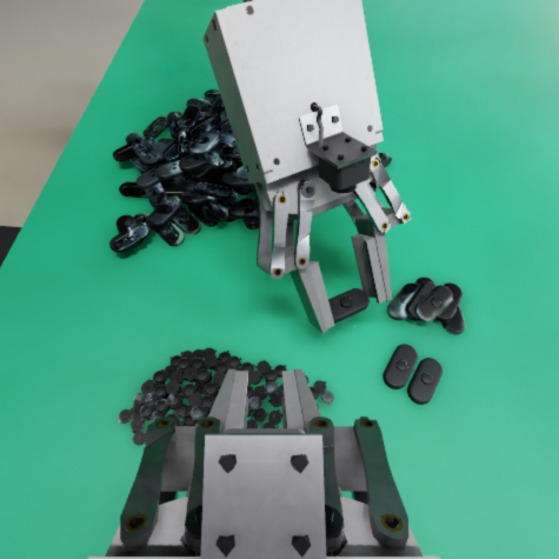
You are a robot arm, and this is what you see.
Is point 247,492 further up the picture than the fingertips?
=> No
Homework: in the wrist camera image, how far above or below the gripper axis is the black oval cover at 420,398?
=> Down: 2.1in
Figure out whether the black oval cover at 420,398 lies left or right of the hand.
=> Right
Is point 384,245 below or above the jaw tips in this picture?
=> Above
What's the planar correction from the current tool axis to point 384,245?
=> Right: 3.6in / up: 3.1in
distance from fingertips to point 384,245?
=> 5.7in
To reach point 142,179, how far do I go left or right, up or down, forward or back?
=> Left: 5.7in / up: 5.6in / forward: 9.1in
